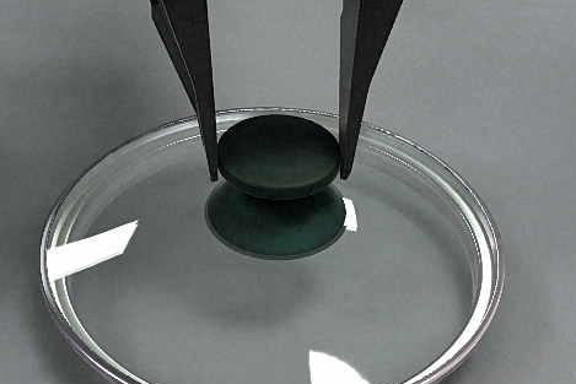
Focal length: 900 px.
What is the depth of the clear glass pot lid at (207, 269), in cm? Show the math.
Real span ≈ 19.3 cm
Edge pixels: (38, 269), (505, 269)
Span in pixels = 505 − 38 = 467 px
Depth = focal length × real span ÷ span in pixels = 900 × 19.3 ÷ 467 = 37.2 cm
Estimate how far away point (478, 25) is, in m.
0.637
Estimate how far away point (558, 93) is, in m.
0.563
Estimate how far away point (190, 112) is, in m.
0.520
